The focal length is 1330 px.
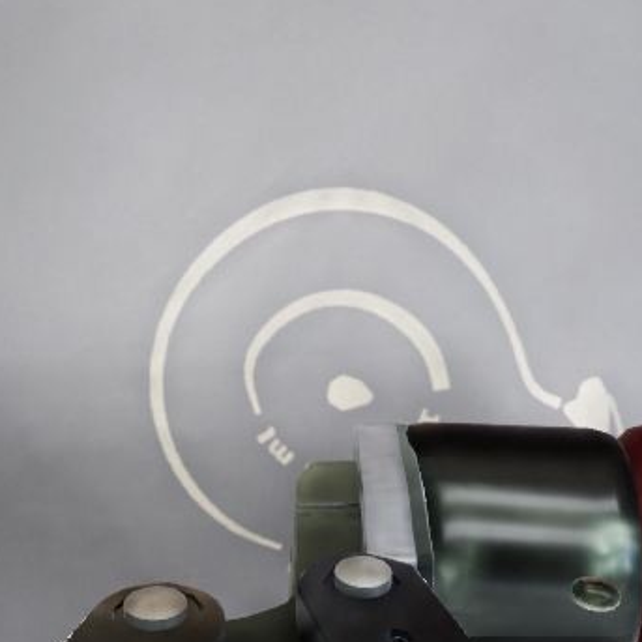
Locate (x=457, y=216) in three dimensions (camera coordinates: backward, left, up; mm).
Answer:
(-211, -21, 16)

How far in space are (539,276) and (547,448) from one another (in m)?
0.061

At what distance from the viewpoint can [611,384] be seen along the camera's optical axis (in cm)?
20.8

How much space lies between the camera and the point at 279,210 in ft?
0.692

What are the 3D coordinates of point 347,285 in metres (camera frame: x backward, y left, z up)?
(-0.209, -0.004, 0.006)

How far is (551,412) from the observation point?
207 mm

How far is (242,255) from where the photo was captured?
8.26 inches

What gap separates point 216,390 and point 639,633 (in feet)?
0.260

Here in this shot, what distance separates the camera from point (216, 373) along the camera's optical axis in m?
0.207

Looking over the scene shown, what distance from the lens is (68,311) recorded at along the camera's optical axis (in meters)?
0.208

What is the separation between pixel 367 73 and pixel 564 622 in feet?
0.327

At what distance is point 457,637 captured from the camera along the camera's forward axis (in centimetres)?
11.3

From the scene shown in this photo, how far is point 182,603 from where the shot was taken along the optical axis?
116mm

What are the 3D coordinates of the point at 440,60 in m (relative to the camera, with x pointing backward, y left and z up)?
(-0.215, -0.019, 0.042)

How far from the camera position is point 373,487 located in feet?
0.475

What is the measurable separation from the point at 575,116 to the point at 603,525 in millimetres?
86
